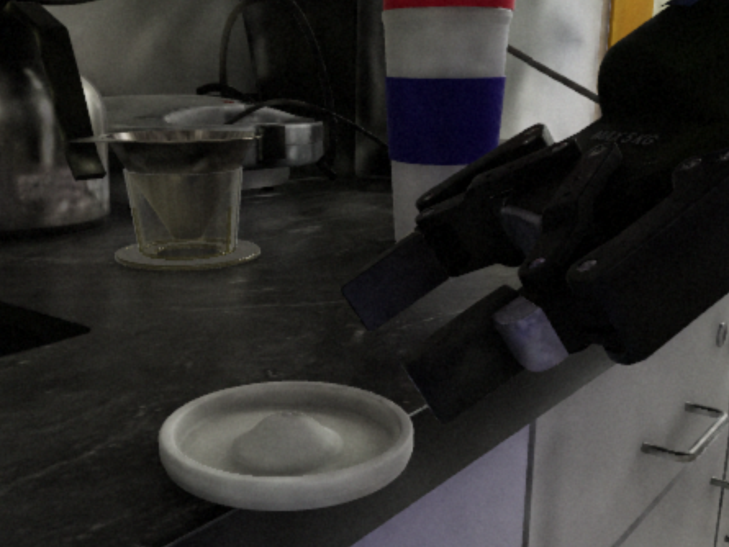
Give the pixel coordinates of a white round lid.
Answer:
(328,429)

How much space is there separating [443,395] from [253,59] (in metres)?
0.851

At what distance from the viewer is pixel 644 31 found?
0.268m

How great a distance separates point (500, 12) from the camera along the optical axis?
1.873 ft

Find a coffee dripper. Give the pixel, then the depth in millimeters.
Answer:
(192, 205), 540 millimeters

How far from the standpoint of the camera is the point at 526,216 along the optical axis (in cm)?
27.0

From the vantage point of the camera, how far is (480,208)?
0.305m

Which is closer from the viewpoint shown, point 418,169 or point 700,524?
point 418,169

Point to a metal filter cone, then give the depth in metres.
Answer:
[174,149], 0.521 metres

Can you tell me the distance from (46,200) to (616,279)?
530 millimetres

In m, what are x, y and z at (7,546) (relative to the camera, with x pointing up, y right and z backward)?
(-0.073, -0.095, -0.221)

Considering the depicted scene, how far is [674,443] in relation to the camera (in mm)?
665

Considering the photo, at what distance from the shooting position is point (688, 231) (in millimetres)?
207

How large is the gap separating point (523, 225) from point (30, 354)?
231mm

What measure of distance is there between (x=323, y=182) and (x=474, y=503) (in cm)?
62.0

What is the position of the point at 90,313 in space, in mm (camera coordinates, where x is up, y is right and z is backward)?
(-21, -144, -442)

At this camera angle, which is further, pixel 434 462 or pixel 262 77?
pixel 262 77

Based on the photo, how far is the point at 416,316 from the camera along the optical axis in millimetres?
438

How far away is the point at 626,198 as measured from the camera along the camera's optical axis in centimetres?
24.5

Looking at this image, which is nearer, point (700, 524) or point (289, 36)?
point (700, 524)
